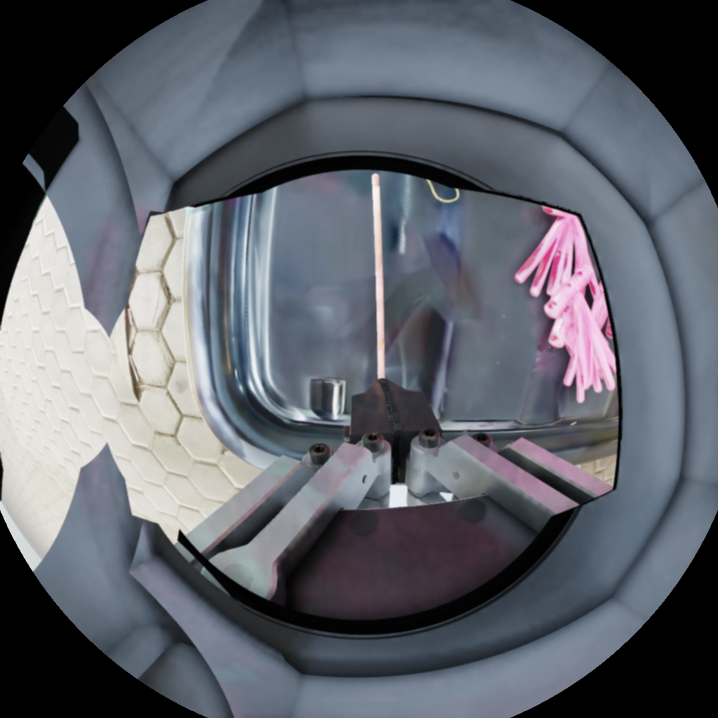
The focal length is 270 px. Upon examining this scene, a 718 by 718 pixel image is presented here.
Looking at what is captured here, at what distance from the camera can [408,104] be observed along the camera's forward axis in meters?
0.01

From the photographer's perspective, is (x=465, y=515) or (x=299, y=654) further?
(x=465, y=515)

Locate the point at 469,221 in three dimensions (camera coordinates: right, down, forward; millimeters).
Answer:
(70, -87, 145)

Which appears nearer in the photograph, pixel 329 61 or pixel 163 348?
pixel 329 61

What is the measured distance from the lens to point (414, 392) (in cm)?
9.7

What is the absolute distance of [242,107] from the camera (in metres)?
0.01

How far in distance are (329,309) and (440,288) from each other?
0.07 meters

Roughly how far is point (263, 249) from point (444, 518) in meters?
0.16

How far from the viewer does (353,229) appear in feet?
0.47

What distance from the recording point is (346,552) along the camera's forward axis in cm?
3.4

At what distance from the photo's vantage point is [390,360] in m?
0.17

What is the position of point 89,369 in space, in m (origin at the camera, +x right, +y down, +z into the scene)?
(-0.890, 0.036, 0.566)

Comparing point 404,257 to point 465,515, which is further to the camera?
point 404,257

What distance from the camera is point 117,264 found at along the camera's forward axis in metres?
0.01

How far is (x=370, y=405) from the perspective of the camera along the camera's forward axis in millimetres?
88

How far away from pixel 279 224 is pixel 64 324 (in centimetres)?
105.9

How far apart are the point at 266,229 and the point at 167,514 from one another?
43.38 inches
